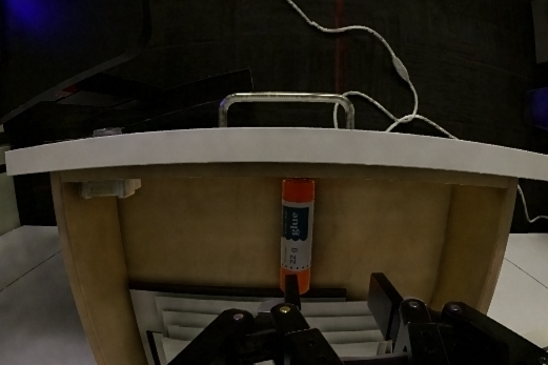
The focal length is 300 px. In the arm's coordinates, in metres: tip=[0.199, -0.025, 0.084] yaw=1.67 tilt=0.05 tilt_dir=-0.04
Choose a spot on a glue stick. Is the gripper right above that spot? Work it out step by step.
Glue stick: at (298, 189)
Spot straight below the gripper: (313, 224)
Offset right in the image ~ -0.017 m
Offset up in the image ~ 0.038 m
Image right, in the arm's axes = (cos(yaw), sin(yaw)) = (cos(1.67), sin(1.67)) = (-0.099, 0.995)
Image up, in the arm's axes = (-sin(yaw), cos(yaw)) = (-0.995, -0.099)
Move = offset right * image right + offset up * image up = -0.017 * (-0.099, 0.995) + 0.038 * (-0.995, -0.099) = (-0.036, -0.021) m
Goal = tip + move = (0.199, -0.025) + (-0.036, -0.021) = (0.163, -0.046) m
Length of the move = sqrt((-0.036)**2 + (-0.021)**2) = 0.042 m
Lined up (within 0.02 m)? 0.042 >= 0.02, so no
